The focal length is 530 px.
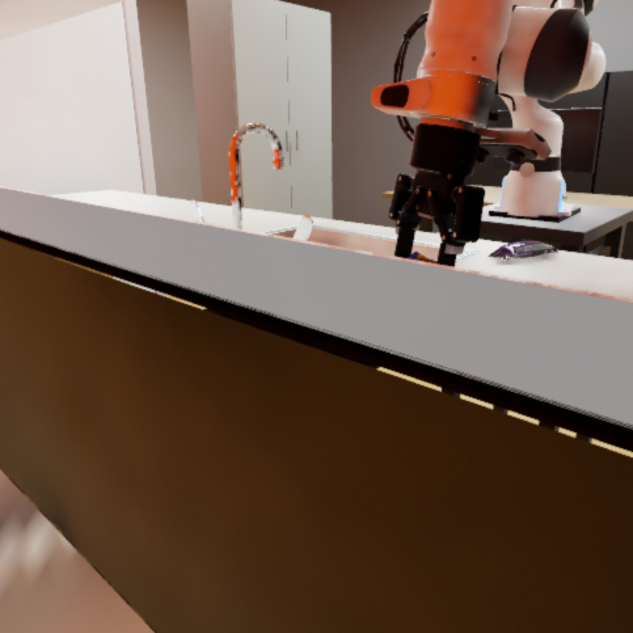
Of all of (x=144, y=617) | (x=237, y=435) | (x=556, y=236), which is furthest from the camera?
(x=144, y=617)

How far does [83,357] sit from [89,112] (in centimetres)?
120.7

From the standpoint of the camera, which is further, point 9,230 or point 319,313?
point 9,230

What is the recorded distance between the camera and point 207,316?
80.0 cm

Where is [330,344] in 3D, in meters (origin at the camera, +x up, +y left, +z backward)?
(-0.032, -0.018, -0.633)

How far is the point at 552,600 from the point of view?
1.702ft

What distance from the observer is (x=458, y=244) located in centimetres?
57.0

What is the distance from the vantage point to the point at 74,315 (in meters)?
1.138

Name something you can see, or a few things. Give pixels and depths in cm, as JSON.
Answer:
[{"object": "purple snack bar", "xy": [510, 249], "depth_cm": 92.5}]

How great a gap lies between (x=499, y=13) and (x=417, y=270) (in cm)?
27.7

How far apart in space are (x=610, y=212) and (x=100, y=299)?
123.0 centimetres

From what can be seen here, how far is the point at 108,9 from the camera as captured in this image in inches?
75.81

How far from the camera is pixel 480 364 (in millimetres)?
498

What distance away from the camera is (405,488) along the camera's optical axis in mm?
614

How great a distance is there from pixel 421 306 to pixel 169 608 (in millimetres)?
1011

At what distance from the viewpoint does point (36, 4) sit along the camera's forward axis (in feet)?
3.485

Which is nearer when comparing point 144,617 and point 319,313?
point 319,313

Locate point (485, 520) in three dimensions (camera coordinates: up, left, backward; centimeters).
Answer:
(-21.0, -17.5, -54.9)
